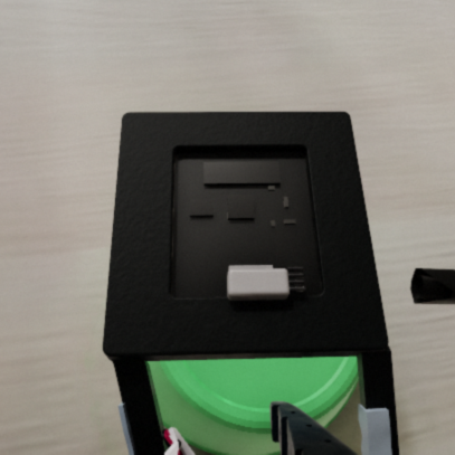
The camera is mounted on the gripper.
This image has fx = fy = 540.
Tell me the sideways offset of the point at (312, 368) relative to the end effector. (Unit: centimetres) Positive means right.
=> +3.2
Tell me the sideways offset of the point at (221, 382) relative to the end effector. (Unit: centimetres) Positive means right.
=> -0.2
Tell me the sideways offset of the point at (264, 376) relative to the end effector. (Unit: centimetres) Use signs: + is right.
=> +1.4
